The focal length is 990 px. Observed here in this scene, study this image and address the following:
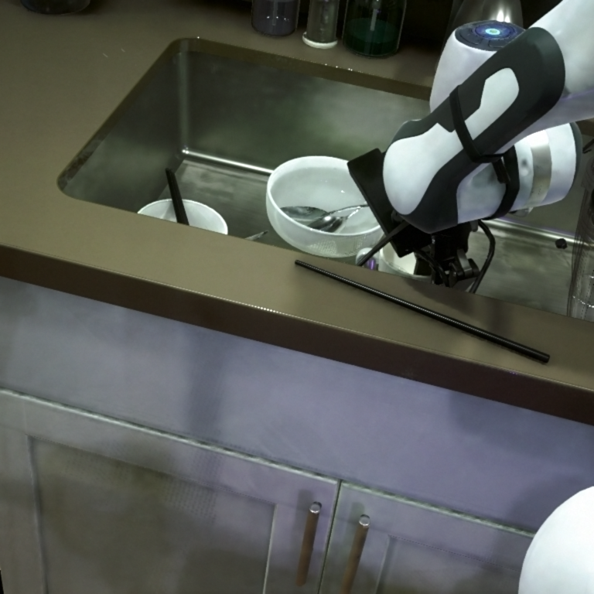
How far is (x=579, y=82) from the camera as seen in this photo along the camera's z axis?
0.687 meters

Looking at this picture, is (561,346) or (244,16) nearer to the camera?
(561,346)

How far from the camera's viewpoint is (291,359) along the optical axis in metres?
0.929

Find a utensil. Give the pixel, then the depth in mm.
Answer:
[541,356], 865 mm

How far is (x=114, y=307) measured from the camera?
946 mm

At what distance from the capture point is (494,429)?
0.918 metres

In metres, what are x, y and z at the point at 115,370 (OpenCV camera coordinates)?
(-0.184, 0.075, 1.000)

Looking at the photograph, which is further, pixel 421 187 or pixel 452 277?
pixel 452 277

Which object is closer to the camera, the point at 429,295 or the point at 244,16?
the point at 429,295

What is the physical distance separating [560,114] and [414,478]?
1.380 feet

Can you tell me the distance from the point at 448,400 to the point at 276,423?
0.180 meters

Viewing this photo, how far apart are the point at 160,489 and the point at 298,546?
0.167 meters

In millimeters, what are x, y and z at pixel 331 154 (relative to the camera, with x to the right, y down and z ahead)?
(47, -195, 1352)

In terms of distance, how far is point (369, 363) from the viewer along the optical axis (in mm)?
894

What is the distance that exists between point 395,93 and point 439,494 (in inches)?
20.97

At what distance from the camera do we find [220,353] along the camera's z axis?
94.7 centimetres

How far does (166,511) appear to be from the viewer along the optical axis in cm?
113.3

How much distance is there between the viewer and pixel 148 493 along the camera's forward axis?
1.121 m
